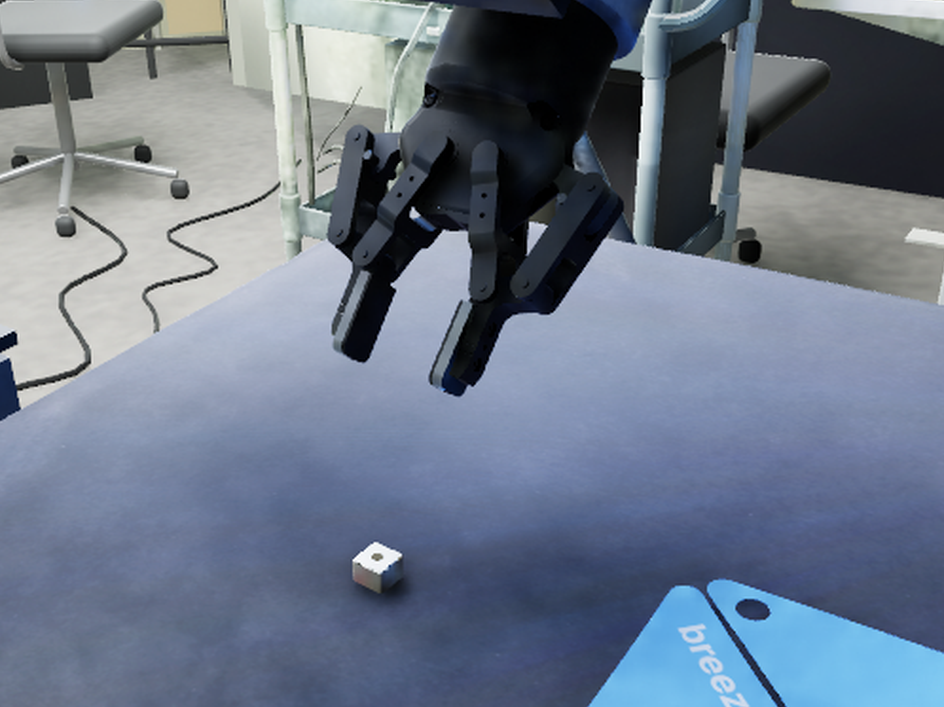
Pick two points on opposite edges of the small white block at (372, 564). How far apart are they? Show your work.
True span: about 2.2 cm
Edges: (356, 556), (399, 578)
Span in pixels = sqrt((399 - 356)^2 + (578 - 556)^2) = 48 px
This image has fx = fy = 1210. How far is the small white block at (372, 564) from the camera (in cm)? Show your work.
Depth = focal length * true span / span in pixels = 1210 * 2.2 / 48 = 55.5 cm
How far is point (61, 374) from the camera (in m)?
2.369
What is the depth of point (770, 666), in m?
0.474
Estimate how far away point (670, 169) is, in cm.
167.7
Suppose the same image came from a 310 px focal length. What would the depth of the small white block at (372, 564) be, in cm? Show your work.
Depth = focal length * true span / span in pixels = 310 * 2.2 / 48 = 14.2 cm
